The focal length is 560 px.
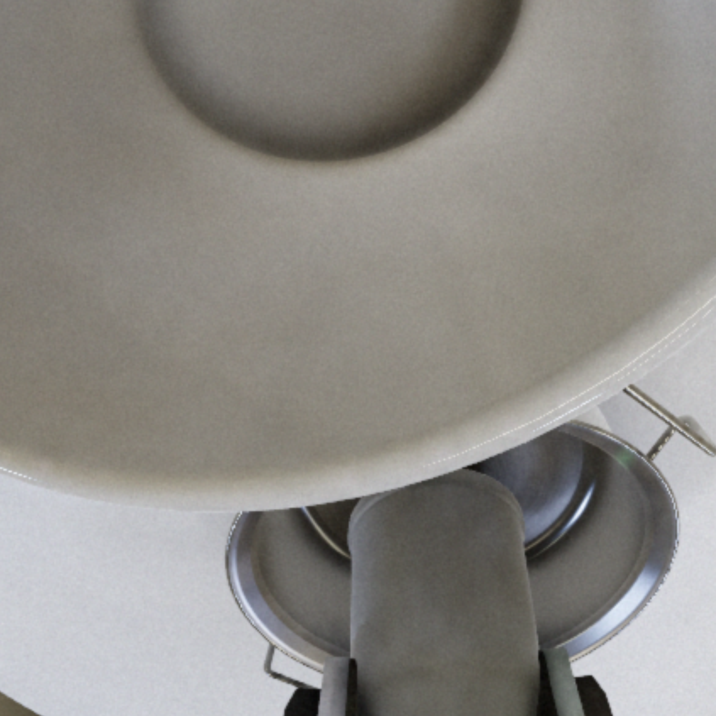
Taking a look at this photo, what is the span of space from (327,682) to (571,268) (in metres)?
0.10

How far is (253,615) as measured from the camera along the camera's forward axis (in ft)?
0.41

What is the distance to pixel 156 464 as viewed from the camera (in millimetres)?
27

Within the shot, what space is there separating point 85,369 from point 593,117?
0.137 feet

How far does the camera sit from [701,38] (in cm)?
2.7

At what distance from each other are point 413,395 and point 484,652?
83mm

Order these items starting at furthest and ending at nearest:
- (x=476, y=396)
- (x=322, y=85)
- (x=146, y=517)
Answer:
1. (x=146, y=517)
2. (x=322, y=85)
3. (x=476, y=396)

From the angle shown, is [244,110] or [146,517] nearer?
[244,110]

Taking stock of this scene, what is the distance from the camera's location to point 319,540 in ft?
0.53

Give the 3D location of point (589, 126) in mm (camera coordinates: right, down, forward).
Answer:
(18, -18, 38)

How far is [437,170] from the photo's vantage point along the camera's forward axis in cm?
6.6

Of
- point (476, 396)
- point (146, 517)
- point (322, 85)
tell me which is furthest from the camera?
point (146, 517)

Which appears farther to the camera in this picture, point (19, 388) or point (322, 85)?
point (322, 85)

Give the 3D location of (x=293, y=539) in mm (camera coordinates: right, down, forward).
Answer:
(-18, 51, 153)

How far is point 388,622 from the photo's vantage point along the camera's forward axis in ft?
0.33

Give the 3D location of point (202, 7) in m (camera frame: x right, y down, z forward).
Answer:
(-0.032, -0.067, 0.091)

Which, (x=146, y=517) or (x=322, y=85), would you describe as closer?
(x=322, y=85)

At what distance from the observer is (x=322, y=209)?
0.07 m

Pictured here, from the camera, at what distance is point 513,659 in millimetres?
90

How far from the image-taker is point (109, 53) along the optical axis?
0.08 meters

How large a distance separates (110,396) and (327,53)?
87 mm

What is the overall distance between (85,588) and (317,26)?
21.1cm

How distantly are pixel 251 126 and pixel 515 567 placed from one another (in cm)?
10.6
